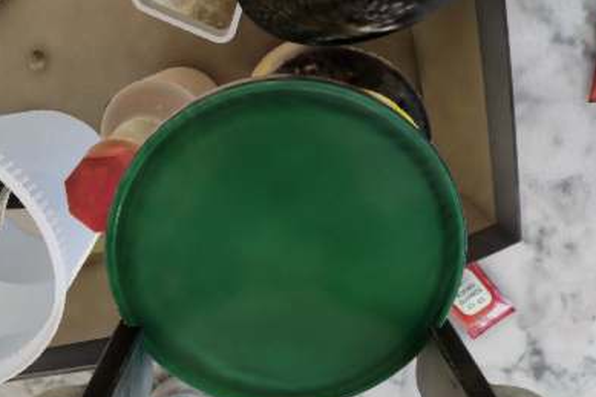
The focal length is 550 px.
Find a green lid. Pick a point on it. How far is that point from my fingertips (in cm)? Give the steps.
Where the fingertips would meet: pixel (282, 330), depth: about 15.8 cm
Green lid: pixel (216, 252), depth: about 13.3 cm
Ahead = object depth - fingertip depth = 13.3 - 15.8 = -2.5 cm
Right of the fingertips: about -1.7 cm
Down from the fingertips: about -2.4 cm
Total distance = sqrt(ahead^2 + right^2 + down^2) = sqrt((-2.5)^2 + (-1.7)^2 + (-2.4)^2) = 3.9 cm
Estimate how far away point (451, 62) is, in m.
0.27
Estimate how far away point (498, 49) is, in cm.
21.5
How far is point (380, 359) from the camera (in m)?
0.14
